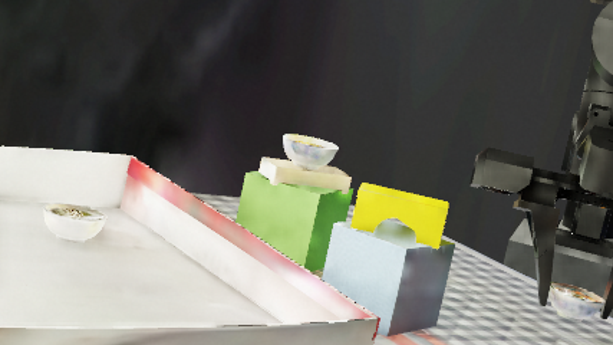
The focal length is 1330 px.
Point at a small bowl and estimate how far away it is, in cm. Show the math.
Location: (564, 296)
Edges: (548, 294), (598, 311)
Apparent span = √((598 − 548)² + (311 − 294)²) = 53 px
Real span ≈ 3.7 cm
Distance = focal length × real span ÷ apparent span = 1330 × 3.7 ÷ 53 = 92.8 cm
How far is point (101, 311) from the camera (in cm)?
75.3
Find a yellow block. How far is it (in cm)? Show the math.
Location: (371, 196)
Edges: (354, 205), (443, 225)
Apparent span = √((443 − 354)² + (225 − 205)²) = 91 px
Real span ≈ 5.9 cm
Distance = focal length × real span ÷ apparent span = 1330 × 5.9 ÷ 91 = 86.2 cm
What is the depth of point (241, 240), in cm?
86.0
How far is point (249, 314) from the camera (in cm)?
81.5
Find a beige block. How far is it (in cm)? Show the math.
Location: (319, 177)
Edges: (260, 169), (350, 182)
Apparent span = √((350 − 260)² + (182 − 169)²) = 91 px
Real span ≈ 6.6 cm
Distance = focal length × real span ÷ apparent span = 1330 × 6.6 ÷ 91 = 96.5 cm
